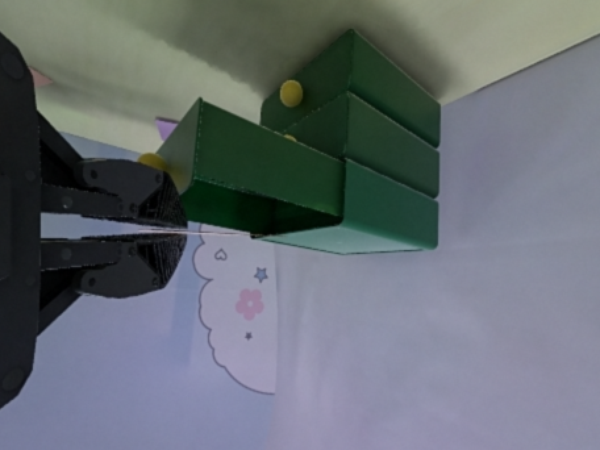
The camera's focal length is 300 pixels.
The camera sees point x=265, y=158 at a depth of 25.7 centimetres.
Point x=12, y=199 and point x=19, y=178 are 0.5 centimetres apart.
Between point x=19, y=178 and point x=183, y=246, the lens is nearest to point x=19, y=178.
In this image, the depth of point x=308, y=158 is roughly 29.1 centimetres.
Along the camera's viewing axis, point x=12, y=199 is 6.0 centimetres out.
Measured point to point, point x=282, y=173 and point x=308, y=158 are 3.8 centimetres apart.
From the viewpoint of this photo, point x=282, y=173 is 26.7 centimetres away.
